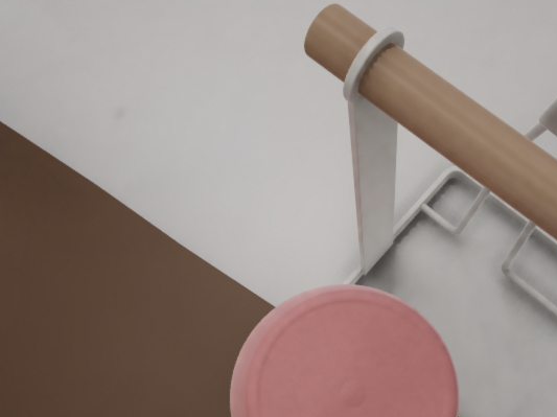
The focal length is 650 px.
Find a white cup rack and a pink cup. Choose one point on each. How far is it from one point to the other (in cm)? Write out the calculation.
White cup rack: pixel (548, 213), depth ~ 14.9 cm
Pink cup: pixel (350, 407), depth ~ 16.2 cm
Gap in the image plane ~ 6.4 cm
Depth gap = 16.2 - 14.9 = 1.3 cm
Distance = sqrt(gap in the image plane**2 + depth gap**2) = sqrt(6.4**2 + 1.3**2) = 6.5 cm
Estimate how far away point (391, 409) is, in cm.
16.2
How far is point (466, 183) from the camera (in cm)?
34.1
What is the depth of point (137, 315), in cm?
33.3
